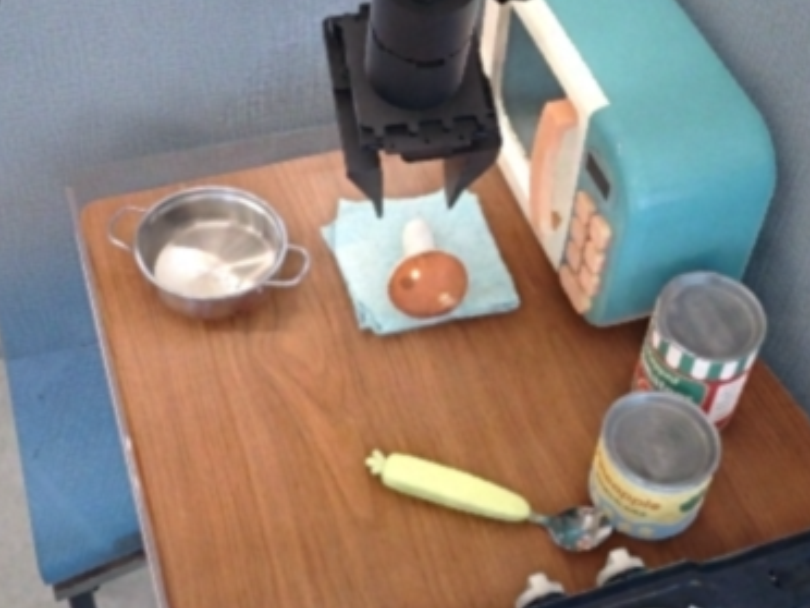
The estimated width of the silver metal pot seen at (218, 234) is ten centimetres.
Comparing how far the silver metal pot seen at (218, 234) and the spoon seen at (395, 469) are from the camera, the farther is the silver metal pot.
